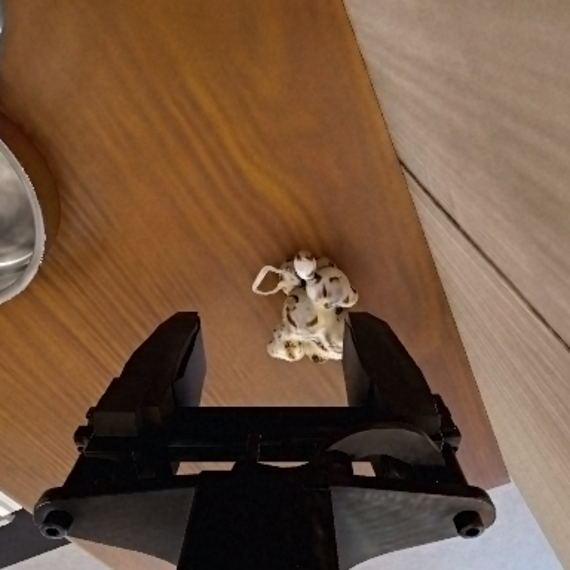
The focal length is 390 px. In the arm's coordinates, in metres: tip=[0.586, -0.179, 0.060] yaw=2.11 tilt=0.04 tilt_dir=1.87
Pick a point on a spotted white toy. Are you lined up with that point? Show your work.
Spotted white toy: pixel (312, 303)
Spot straight below the gripper: (272, 257)
Gap right in the picture ≈ 0.018 m
Gap up in the picture ≈ -0.009 m
Picture right, in the arm's axes = (cos(yaw), sin(yaw)) = (cos(2.11), sin(2.11)) = (-0.513, 0.858)
Picture up, in the arm's axes = (-sin(yaw), cos(yaw)) = (-0.858, -0.513)
Move = gap right × picture right + gap up × picture up = 0.018 × (-0.513, 0.858) + (-0.009) × (-0.858, -0.513) = (-0.002, 0.020) m
Target = tip + move = (0.586, -0.179) + (-0.002, 0.020) = (0.584, -0.159) m
Distance to move = √((-0.002)² + 0.020²) = 0.02010 m
Lined up (within 0.02 m)? 0.02010 ≥ 0.02, so no
